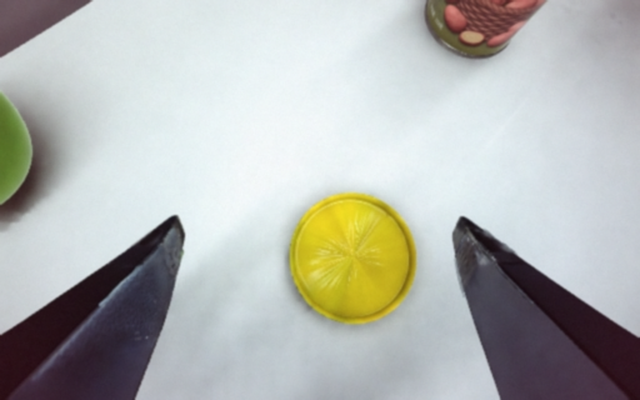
Find the left/right offset of point x=334, y=286 relative to the tips of the gripper. Answer in a sentence.
The left/right gap between the gripper fingers and point x=334, y=286 measures 0.8 cm right.
In image terms, is point x=271, y=103 left of the end effector? (yes/no)
yes
find the forward offset of point x=271, y=103 from the fingertips along the gripper's axis
Answer in a sentence.
To be level with point x=271, y=103, the gripper must still advance 11.8 cm.
What is the current distance between the fingertips and point x=248, y=261? Tell me briefly.
Straight-line range from the fingertips to point x=248, y=261: 8.4 cm.
Is point x=334, y=286 beyond where the jaws end up after a 4 cm advance along their pointing direction? (yes/no)
no
